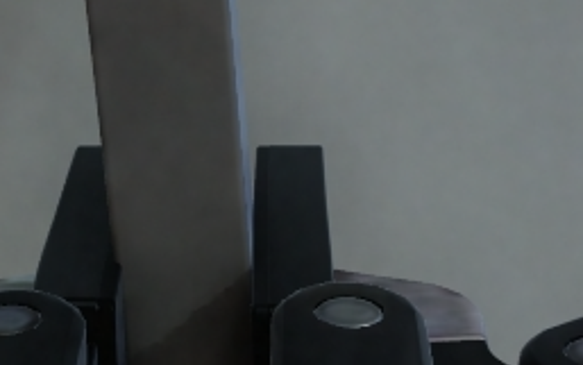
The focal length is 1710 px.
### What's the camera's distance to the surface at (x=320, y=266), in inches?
Depth: 5.7 inches.

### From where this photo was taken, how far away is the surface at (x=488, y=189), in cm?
The camera is 21.5 centimetres from the surface at (x=488, y=189).

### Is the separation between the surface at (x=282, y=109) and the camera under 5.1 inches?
No.

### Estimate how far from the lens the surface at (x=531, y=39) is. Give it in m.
Depth: 0.208 metres.

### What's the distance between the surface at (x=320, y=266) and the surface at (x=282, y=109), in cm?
6.8 centimetres

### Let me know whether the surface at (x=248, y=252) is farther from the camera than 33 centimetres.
No.

